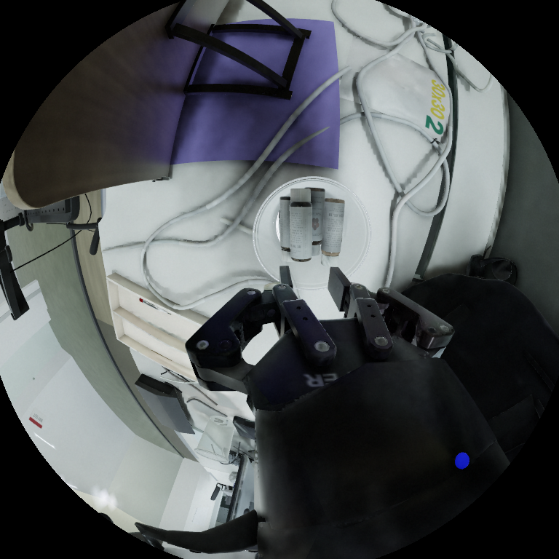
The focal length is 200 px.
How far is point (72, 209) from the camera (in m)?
0.24
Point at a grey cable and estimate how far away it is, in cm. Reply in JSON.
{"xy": [405, 121], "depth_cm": 17.2}
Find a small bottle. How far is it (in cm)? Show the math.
Pixel: (300, 217)
Edges: (289, 225), (312, 225)
Span in pixels = 312 - 289 = 23 px
Actual span: about 2.3 cm
Distance = focal length * actual span / span in pixels = 200 * 2.3 / 23 = 20.0 cm
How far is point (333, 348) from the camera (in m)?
0.07
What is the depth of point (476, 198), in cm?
20.0
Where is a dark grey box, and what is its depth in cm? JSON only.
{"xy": [161, 407], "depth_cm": 47.1}
